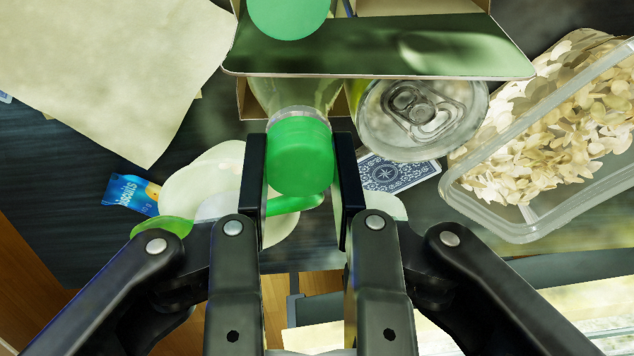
the beige napkins at pixel (65,3) horizontal offset from tool tip: Left by 15.7 cm
the beige napkins at pixel (65,3) along-axis offset from the gripper tips: 16.0 cm
